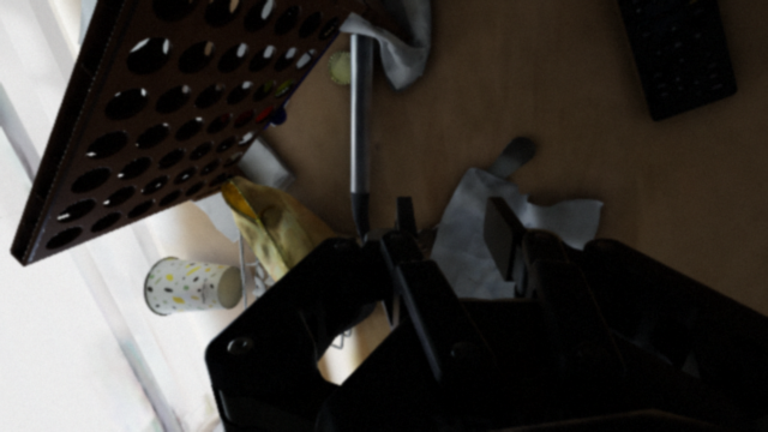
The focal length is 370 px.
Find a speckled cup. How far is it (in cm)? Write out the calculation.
Position in the image: (219, 285)
Edges: (193, 261), (193, 311)
Size in the image = 311 - 261 = 50 px
Real size ≈ 7.0 cm
Depth = focal length × real size / size in the image = 370 × 7.0 / 50 = 51.8 cm
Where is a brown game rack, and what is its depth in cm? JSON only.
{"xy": [131, 120], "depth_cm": 22.2}
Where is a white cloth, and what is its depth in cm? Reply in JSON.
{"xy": [405, 59], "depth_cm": 34.6}
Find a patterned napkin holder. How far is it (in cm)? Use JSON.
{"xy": [258, 291], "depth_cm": 50.4}
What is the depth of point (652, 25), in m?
0.274
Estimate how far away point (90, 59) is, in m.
0.182
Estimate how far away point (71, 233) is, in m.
0.297
